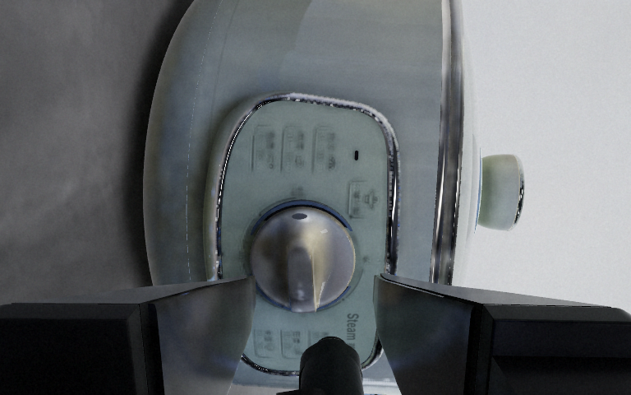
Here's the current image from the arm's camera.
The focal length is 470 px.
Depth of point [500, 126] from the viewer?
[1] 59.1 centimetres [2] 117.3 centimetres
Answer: 1
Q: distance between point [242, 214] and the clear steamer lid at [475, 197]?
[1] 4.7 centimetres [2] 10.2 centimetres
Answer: 2
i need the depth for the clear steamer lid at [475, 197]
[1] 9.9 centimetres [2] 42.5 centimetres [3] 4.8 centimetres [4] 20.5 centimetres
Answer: 4
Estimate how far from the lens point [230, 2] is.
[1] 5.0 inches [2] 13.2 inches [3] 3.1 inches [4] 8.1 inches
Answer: 4
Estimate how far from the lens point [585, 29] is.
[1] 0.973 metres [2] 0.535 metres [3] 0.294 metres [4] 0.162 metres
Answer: 2
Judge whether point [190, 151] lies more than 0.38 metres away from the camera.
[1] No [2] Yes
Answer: 1
